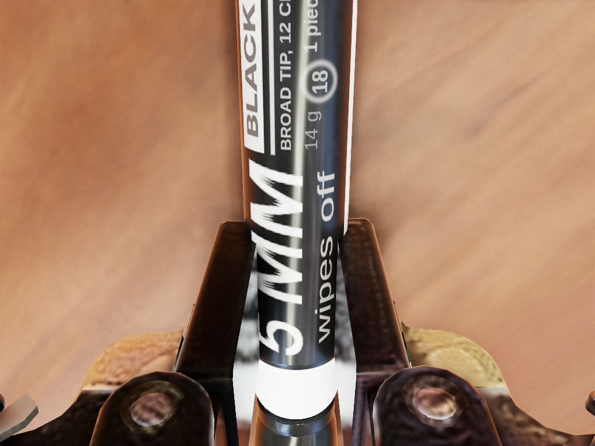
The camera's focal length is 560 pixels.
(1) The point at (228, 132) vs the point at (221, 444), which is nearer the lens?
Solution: the point at (221, 444)
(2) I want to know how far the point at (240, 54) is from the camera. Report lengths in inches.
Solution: 3.1 inches
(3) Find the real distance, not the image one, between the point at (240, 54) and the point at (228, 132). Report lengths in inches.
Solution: 0.8 inches
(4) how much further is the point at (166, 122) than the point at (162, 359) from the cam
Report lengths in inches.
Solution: 1.0 inches
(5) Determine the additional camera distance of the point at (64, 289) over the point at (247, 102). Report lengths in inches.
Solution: 1.2 inches
